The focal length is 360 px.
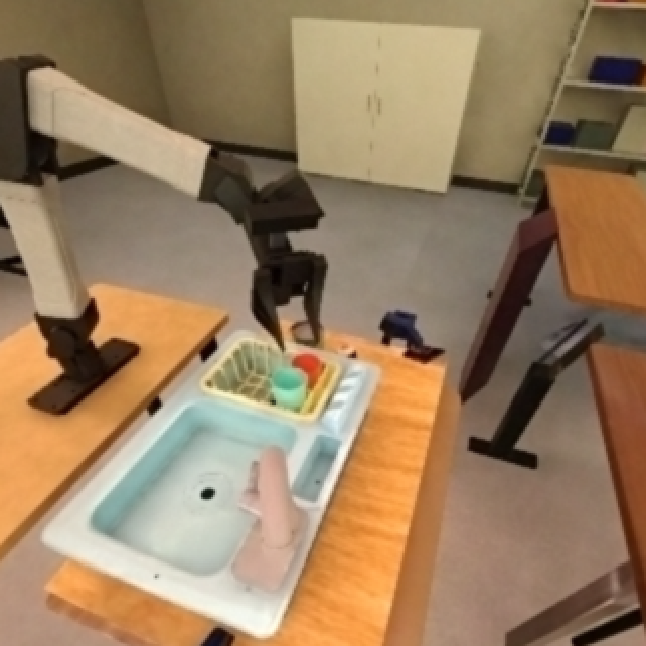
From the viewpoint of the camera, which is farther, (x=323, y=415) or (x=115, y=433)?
(x=115, y=433)

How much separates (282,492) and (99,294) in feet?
3.021

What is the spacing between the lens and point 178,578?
318mm

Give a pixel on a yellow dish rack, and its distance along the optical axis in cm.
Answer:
[323, 385], 58.8 cm

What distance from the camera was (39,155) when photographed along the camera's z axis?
513 millimetres

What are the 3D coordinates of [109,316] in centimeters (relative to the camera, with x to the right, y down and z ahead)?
(-49.0, -0.1, 88.8)

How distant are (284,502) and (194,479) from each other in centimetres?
29.8

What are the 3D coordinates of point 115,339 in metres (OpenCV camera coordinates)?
(-0.429, 0.044, 0.790)

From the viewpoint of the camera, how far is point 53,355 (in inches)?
24.97

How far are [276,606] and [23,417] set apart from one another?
23.08 inches

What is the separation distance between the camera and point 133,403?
0.661 metres

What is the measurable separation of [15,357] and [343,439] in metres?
0.717

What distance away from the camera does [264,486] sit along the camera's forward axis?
232 mm

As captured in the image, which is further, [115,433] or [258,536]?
[115,433]

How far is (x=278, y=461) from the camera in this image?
24.8 cm

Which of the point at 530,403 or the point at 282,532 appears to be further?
the point at 530,403

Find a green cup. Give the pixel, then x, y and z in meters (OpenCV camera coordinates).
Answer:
(290, 395), at (-0.044, 0.102, 0.484)

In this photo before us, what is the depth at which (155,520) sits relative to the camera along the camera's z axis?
42.0cm

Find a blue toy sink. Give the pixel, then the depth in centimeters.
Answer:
[234,516], 42.2 centimeters

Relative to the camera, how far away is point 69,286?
59.4 centimetres
